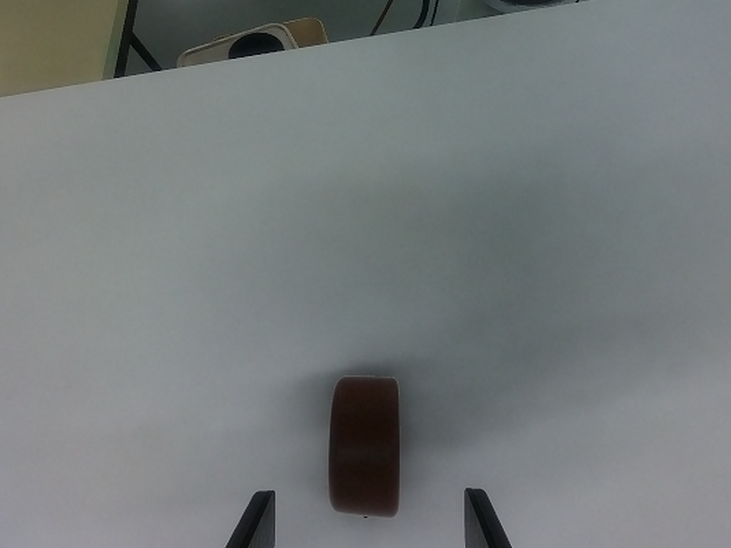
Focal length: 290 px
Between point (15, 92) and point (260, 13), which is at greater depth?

Point (260, 13).

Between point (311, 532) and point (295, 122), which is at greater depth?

Point (295, 122).

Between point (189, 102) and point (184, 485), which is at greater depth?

Point (189, 102).

